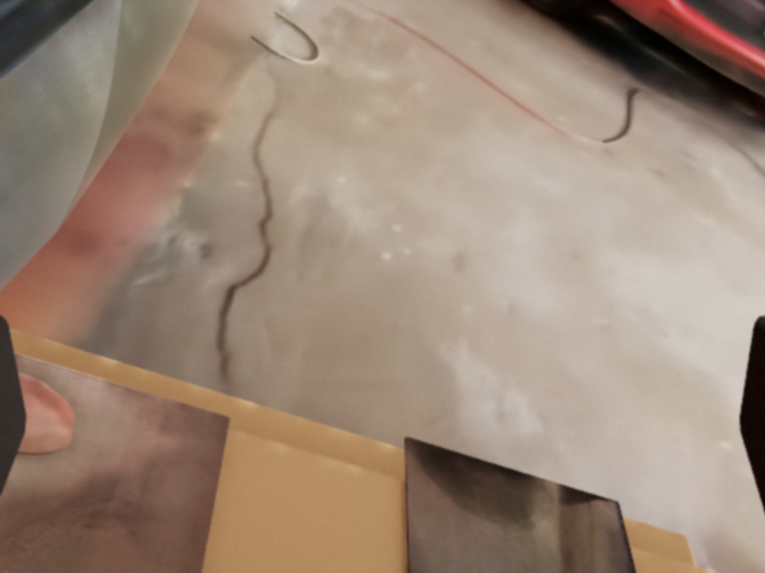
the point at <260, 516> left-right relation to gripper: left
remaining stroke from the jaw tips to the point at <241, 572> (centimetres): 10.6
the point at <241, 572> height off gripper centerline, wrist view (centimetres; count up as positive): -12.4
the point at <435, 571> distance from fingertips (centimetres): 19.4
required lateral move for the point at <241, 572>: left
Gripper-view vertical move to the point at <260, 516>: down
